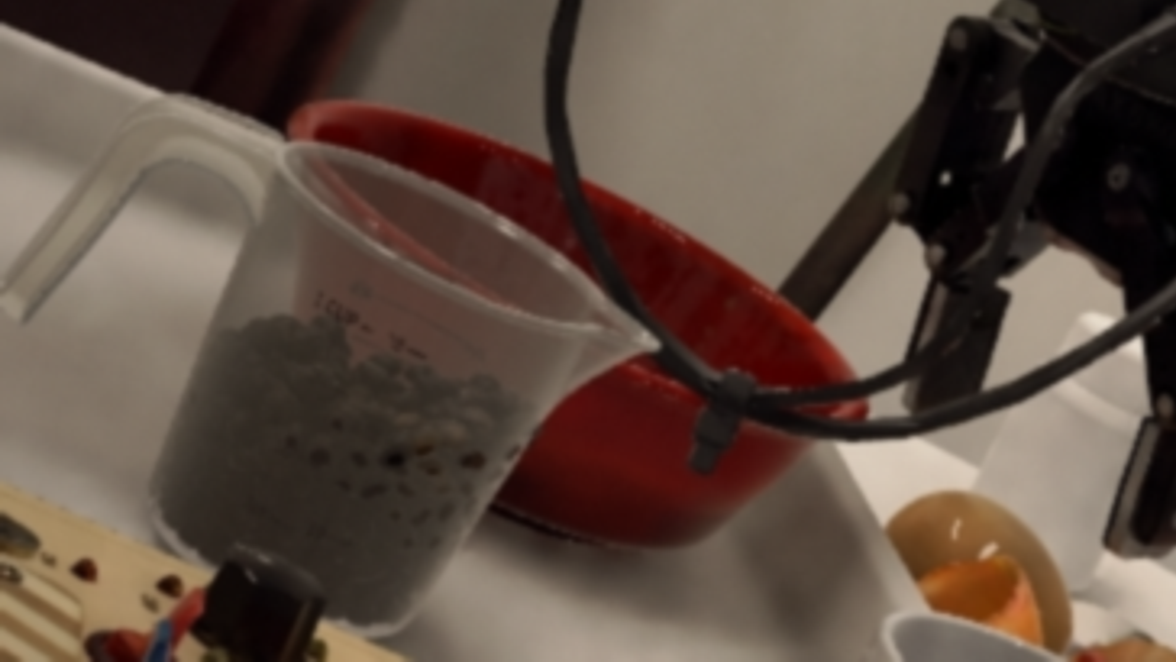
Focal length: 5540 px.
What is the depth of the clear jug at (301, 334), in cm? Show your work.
True size ≈ 10.2 cm
Opposite edges: (149, 509), (435, 182)
Size in the image = √((435 − 149)² + (509 − 182)²) = 434 px
Depth = focal length × true size ÷ size in the image = 5540 × 10.2 ÷ 434 = 130.2 cm
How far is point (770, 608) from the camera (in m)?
1.404
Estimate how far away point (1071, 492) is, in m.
1.567
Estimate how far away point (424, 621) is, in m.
1.262
